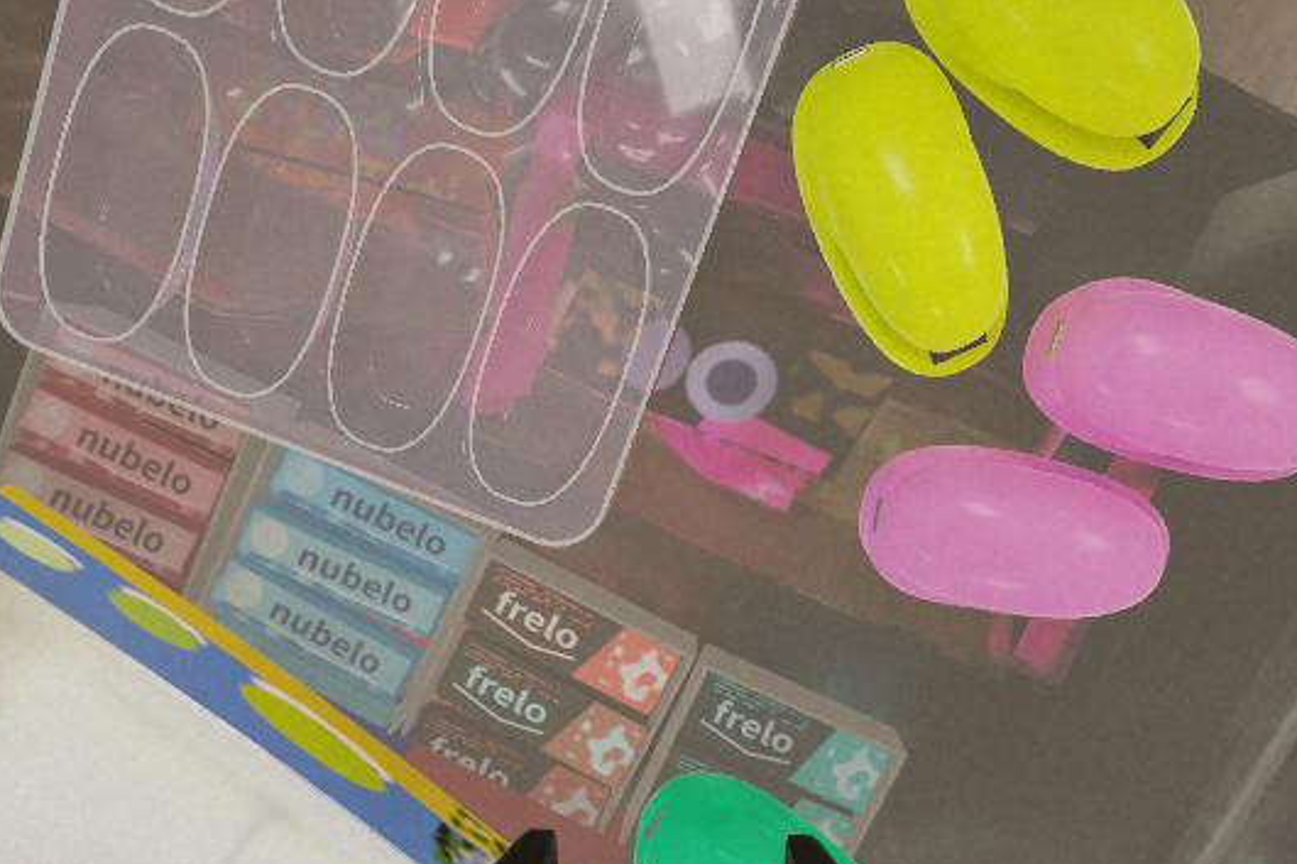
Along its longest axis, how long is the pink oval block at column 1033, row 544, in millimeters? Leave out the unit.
56

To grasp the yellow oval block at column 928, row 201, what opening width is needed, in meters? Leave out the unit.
0.032

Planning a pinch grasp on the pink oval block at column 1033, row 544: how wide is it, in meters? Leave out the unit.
0.031

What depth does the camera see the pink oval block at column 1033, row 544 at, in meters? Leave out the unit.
0.192

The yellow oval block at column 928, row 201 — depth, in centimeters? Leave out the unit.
18.1

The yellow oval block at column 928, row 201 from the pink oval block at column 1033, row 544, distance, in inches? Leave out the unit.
2.4

